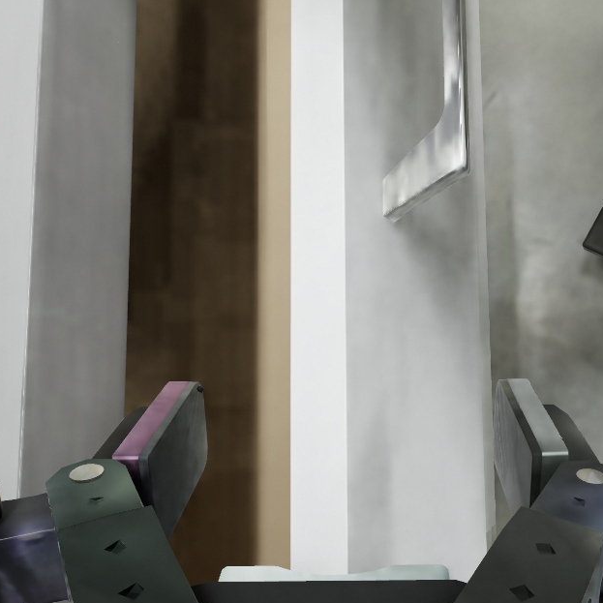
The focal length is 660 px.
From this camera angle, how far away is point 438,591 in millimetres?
80

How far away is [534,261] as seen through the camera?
3.346 feet

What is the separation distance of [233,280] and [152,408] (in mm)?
271

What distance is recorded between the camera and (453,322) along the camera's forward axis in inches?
12.08

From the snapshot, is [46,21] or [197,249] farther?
[197,249]

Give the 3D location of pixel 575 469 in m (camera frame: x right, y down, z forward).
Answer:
(0.046, 0.028, 0.105)

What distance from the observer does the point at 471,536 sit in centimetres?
31.4

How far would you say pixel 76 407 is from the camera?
0.202 meters

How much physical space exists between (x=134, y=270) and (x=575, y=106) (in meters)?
0.847

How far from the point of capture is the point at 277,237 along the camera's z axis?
396 millimetres

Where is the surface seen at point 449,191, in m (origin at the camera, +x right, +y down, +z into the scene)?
(0.072, -0.053, 0.316)

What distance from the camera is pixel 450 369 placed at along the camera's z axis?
297 mm

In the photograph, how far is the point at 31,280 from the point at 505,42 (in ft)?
3.540

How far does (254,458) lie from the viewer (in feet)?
1.258

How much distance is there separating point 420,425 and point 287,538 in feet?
0.504

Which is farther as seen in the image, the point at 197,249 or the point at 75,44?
the point at 197,249

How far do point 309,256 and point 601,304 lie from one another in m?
0.891

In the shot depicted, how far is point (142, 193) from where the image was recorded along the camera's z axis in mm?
446

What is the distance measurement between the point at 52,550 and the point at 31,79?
143mm

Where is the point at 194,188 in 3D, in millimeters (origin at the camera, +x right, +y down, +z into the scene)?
(-66, -71, 428)
